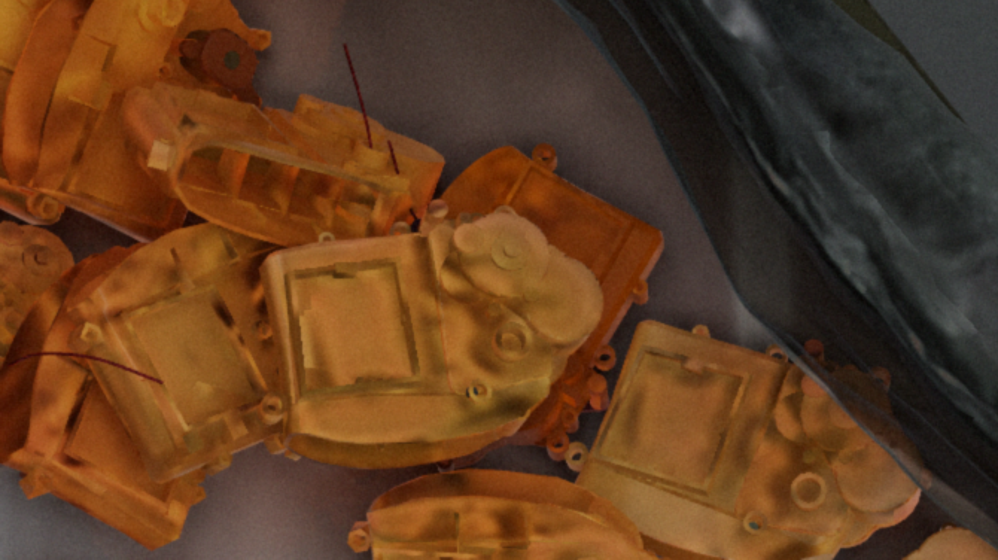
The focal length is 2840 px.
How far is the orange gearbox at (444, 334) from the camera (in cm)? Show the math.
True size ~ 9.7 cm
Opposite edges: (272, 334), (589, 334)
Size in pixels = 589 - 272 = 317 px
Distance from the camera = focal length * true size / size in pixels = 2840 * 9.7 / 317 = 86.9 cm
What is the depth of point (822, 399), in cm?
89.0
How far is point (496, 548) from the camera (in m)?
0.870
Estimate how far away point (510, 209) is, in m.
0.896
